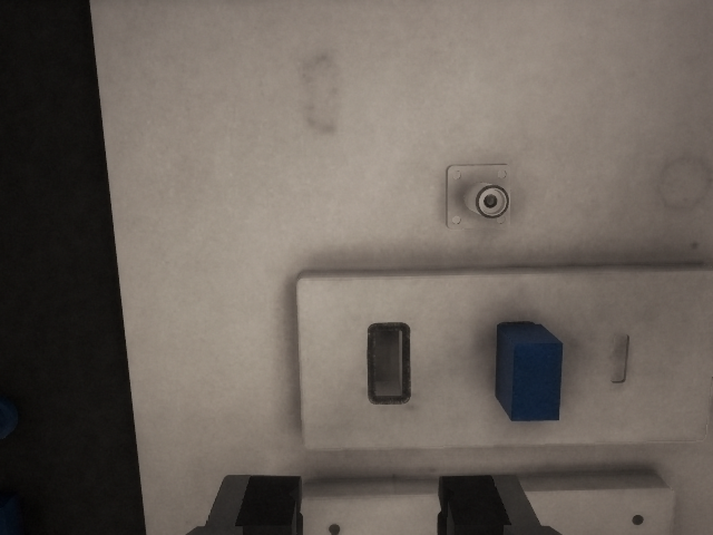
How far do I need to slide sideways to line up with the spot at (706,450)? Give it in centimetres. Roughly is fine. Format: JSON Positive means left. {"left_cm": -10}
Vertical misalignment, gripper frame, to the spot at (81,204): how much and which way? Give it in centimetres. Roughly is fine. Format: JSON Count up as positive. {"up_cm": 5}
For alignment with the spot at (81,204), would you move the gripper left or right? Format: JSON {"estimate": "left"}
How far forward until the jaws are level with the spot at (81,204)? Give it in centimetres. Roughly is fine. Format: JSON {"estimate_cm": 6}
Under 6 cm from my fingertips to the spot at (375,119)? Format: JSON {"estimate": false}
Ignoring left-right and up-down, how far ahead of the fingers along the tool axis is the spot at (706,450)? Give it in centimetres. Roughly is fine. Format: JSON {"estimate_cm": 6}
